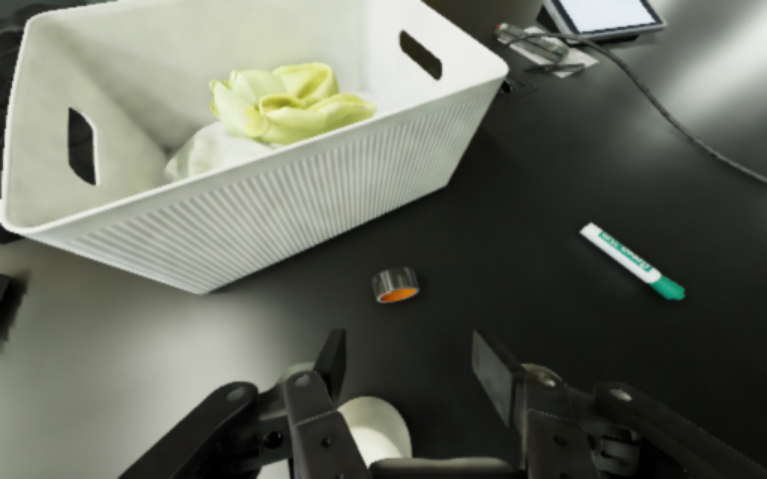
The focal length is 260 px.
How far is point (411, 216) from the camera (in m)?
0.351
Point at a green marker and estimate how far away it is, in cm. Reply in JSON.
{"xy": [601, 243], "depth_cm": 32.5}
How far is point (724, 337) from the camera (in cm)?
28.4
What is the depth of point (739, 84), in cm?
54.5
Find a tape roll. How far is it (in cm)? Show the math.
Pixel: (390, 283)
Edge pixels: (374, 289), (416, 279)
Span in the image = √((416 - 374)² + (289 - 279)²) = 43 px
Real span ≈ 4.4 cm
Distance from the camera = focal length × real span / span in the image = 260 × 4.4 / 43 = 26.6 cm
